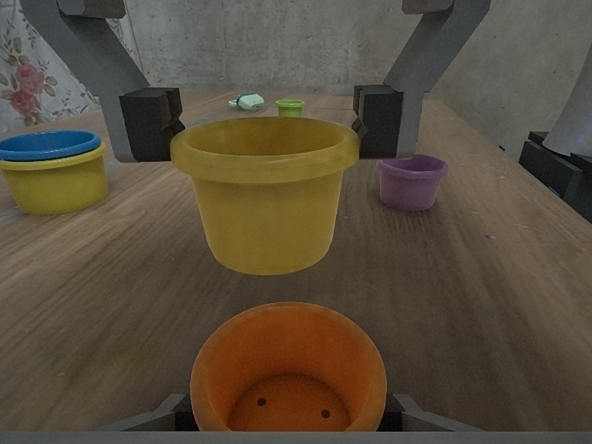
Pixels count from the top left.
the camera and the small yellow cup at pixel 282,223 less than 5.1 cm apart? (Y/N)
N
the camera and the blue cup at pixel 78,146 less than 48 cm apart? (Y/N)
Y
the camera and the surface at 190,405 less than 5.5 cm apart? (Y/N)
N
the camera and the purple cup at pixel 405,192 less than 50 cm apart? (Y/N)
Y
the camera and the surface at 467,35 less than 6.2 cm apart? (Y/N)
N
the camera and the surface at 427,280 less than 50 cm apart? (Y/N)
Y
